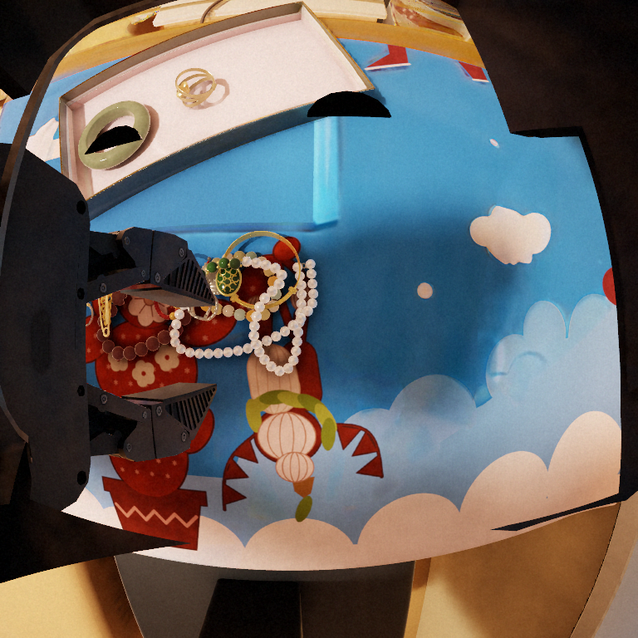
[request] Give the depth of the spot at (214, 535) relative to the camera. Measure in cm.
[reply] 23.3 cm
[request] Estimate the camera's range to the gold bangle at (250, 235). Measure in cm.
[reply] 24.8 cm
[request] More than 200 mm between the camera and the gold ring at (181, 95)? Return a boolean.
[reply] true
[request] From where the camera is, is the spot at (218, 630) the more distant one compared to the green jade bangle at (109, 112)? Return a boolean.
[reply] true
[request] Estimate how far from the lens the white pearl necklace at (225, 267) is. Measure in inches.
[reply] 9.0 in
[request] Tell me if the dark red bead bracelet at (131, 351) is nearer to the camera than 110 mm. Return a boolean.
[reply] false
